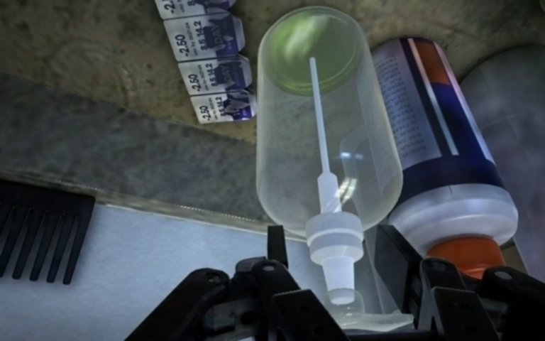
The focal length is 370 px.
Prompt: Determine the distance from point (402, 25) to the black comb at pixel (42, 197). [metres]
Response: 0.257

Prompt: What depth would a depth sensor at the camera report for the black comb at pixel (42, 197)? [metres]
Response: 0.236

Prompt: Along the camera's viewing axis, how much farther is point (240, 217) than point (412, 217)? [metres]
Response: 0.102

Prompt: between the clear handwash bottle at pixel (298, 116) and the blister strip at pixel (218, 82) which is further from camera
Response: blister strip

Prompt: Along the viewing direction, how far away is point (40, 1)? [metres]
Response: 0.219

